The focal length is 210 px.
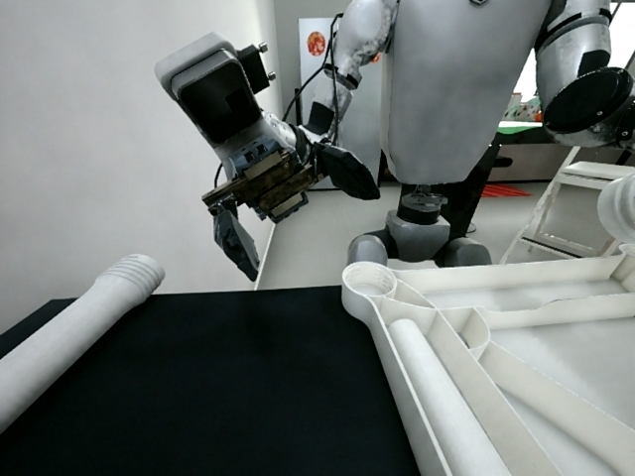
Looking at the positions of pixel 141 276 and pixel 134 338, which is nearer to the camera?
pixel 134 338

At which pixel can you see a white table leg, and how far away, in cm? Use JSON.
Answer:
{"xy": [63, 338], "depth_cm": 17.7}

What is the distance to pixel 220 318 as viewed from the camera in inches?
9.28

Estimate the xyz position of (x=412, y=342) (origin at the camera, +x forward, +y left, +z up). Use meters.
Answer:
(0.173, -0.079, -0.087)

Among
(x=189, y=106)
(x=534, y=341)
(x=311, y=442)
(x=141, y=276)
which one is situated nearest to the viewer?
(x=189, y=106)

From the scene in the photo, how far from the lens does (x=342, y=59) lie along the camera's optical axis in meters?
0.327

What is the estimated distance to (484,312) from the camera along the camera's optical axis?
0.200 m

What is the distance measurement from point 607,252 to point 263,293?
68.93 inches

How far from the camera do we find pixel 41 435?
0.150 metres

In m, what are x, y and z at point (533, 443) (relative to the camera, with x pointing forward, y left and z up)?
(0.115, -0.120, -0.114)

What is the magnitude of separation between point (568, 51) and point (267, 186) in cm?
42.2

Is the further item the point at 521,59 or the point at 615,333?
the point at 521,59

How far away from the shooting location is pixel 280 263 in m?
1.575

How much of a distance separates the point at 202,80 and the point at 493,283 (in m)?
0.351

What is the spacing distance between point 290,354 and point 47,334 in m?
0.203

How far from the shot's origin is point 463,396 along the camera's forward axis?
0.164 metres

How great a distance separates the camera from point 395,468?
13.3 cm

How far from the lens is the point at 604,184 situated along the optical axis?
1.053 m
